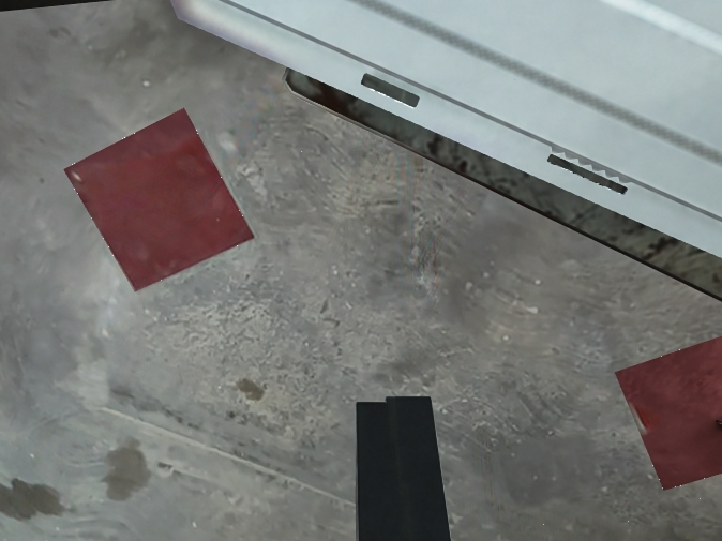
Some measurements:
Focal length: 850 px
How much higher or lower than the tool line is the point at [581, 16], as seen by the wrist camera?
[1] up 5 cm
[2] down 5 cm

1

How far would the fingers have to move in a straight line to touch the point at [524, 192]?
[1] 14 cm
[2] 39 cm
[3] 23 cm

2

Please estimate the fingertips' distance from the point at [522, 114].
[1] 31 cm
[2] 15 cm
[3] 8 cm

3

How far forward, along the gripper's axis, is the point at [581, 16] from the tips of the jaws?
[1] 2 cm
[2] 1 cm
[3] 7 cm
[4] 4 cm

3

gripper to the point at [581, 16]: go left or go right?
[1] left
[2] right

2

